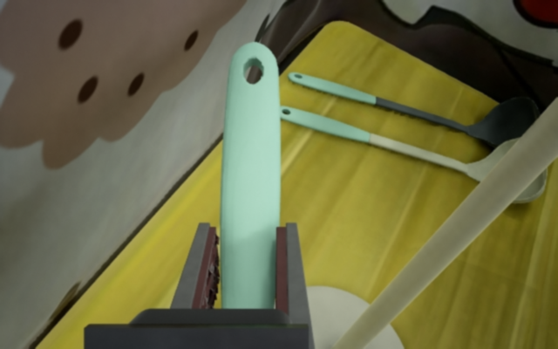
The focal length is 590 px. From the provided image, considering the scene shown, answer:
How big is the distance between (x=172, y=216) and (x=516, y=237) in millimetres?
384

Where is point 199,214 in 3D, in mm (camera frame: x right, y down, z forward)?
(-75, 37, 552)

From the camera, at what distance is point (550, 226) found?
69.0cm

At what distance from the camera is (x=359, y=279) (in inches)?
22.06

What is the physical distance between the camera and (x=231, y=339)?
0.07 metres

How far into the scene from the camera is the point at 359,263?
0.57m

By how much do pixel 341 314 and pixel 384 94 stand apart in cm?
33.3

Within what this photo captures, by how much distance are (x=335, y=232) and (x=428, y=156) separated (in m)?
0.17

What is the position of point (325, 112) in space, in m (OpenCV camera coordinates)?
(0.055, -0.072, 0.696)

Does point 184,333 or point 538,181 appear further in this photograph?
point 538,181

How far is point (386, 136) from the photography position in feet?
2.30

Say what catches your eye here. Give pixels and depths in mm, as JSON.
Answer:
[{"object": "white utensil rack", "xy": [486, 201], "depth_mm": 312}, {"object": "gray ladle", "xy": [500, 118], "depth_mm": 772}]

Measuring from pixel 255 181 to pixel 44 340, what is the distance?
1.052 ft

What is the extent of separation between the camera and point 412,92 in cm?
77.4

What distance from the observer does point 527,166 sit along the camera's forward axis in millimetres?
288

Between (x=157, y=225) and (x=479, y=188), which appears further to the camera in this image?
(x=157, y=225)

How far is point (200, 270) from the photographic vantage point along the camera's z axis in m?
0.16

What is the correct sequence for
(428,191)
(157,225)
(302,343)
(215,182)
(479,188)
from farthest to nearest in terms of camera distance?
(428,191) → (215,182) → (157,225) → (479,188) → (302,343)
